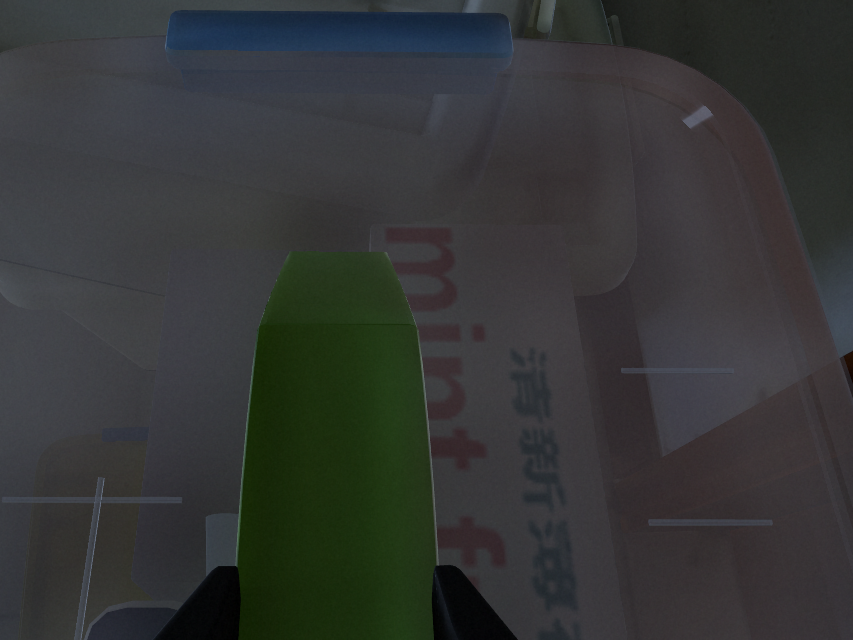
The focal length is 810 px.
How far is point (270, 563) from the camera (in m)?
0.110
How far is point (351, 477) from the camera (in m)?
0.116
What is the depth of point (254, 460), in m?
0.117
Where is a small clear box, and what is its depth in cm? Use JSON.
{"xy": [330, 40], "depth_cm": 19.3}
